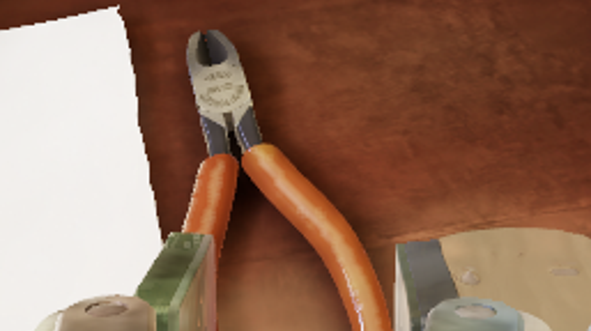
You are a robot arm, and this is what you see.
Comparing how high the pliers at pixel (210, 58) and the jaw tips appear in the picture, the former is higher.
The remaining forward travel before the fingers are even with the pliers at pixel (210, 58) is 126 mm.
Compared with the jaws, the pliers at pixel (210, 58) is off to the left.
